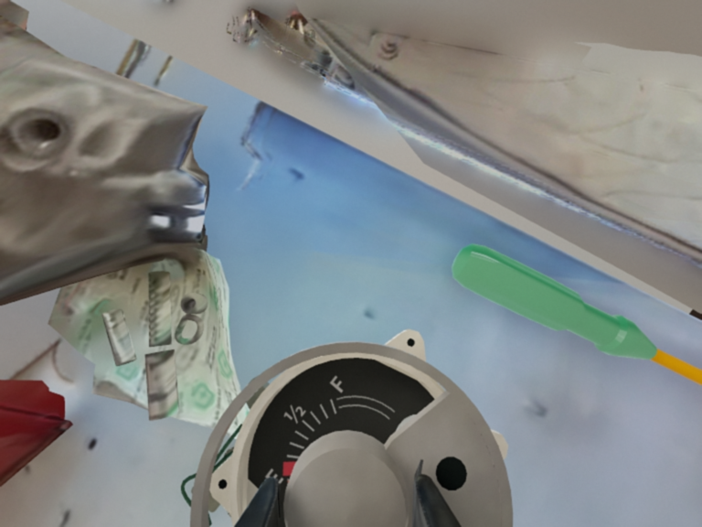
Q1. Please report the left/right offset of the yellow shafted screwdriver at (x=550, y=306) from the gripper. Write numbers in words.
A1. right nine centimetres

Q2. left/right distance from the fingertips to the ridged cylinder at (x=155, y=333)
Write numbers in words.
A2. left ten centimetres

Q3. Project the fingertip-to-ridged cylinder at (x=155, y=333) vector onto the approach axis: how long is it? Write numbers in words.
A3. eight centimetres

Q4. What's the depth to the yellow shafted screwdriver? Write numbers in words.
A4. fifteen centimetres

